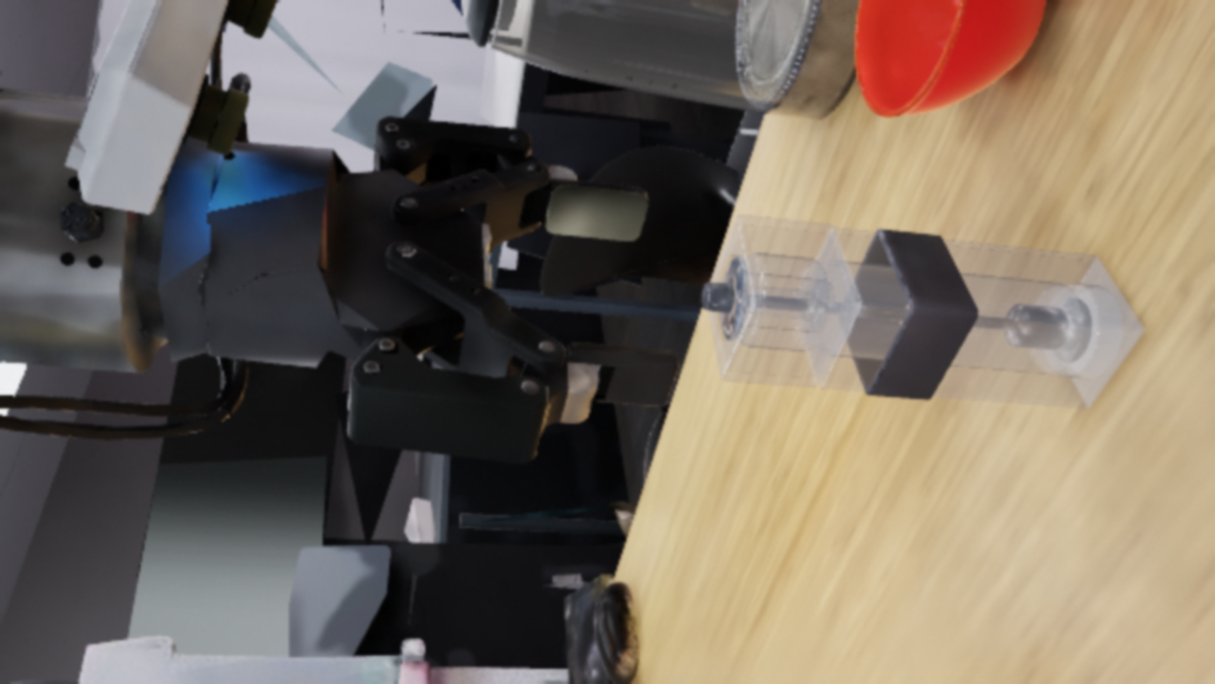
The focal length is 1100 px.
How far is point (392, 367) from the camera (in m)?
0.327
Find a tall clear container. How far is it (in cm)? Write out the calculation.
Position in the image: (997, 325)
Edge pixels: (702, 294), (1138, 338)
Span in pixels = √((1138 − 702)² + (338 − 294)²) = 438 px
Physical span ≈ 16.3 cm
Distance from the camera = focal length × physical span ÷ span in pixels = 1100 × 16.3 ÷ 438 = 40.9 cm
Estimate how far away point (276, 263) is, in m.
0.337
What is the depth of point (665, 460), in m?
1.046
